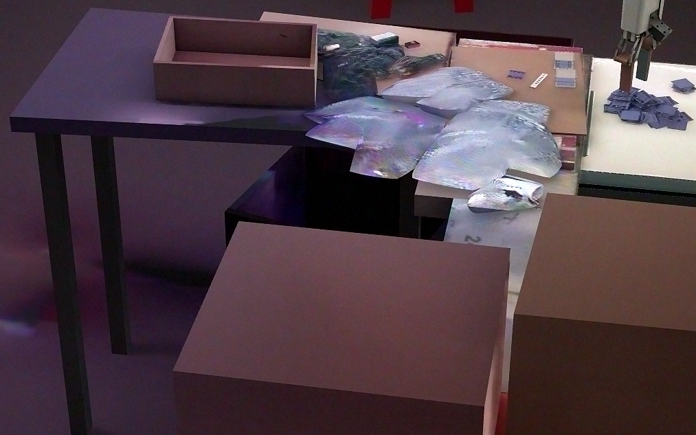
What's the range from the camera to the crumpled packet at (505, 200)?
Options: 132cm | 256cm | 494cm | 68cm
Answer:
256cm
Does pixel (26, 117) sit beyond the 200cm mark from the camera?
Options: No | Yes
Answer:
Yes
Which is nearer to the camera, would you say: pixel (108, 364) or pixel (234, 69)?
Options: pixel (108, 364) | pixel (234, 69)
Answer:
pixel (234, 69)
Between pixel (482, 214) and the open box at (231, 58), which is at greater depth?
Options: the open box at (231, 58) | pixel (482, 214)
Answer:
the open box at (231, 58)
